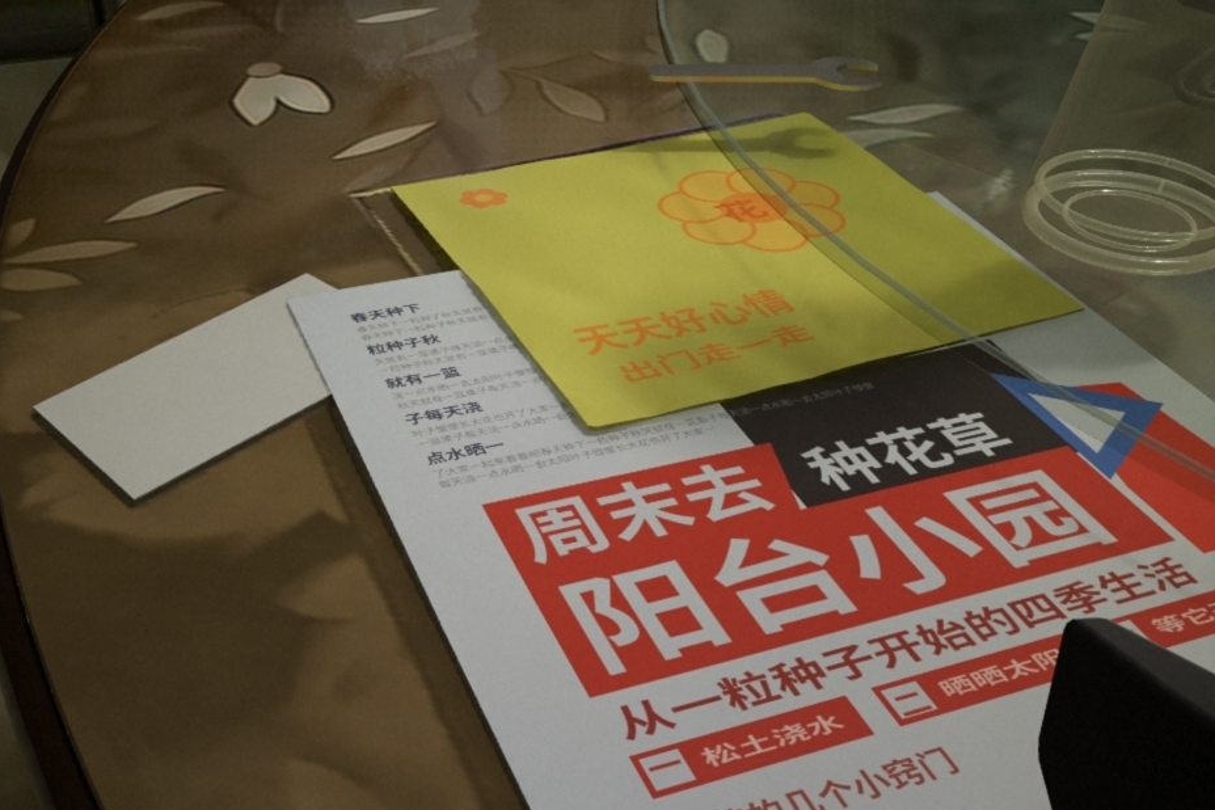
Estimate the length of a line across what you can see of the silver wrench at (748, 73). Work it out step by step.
True size ~ 6.5 cm
Edges: (646, 73), (841, 73)
Size in the image = 841 - 646 = 195 px
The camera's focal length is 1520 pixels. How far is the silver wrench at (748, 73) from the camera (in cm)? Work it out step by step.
Depth = focal length * true size / size in the image = 1520 * 6.5 / 195 = 50.7 cm
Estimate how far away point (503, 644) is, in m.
0.31
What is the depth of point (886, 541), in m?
0.34
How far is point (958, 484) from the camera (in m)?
0.36
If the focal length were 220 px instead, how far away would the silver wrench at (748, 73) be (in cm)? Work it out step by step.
Depth = focal length * true size / size in the image = 220 * 6.5 / 195 = 7.3 cm
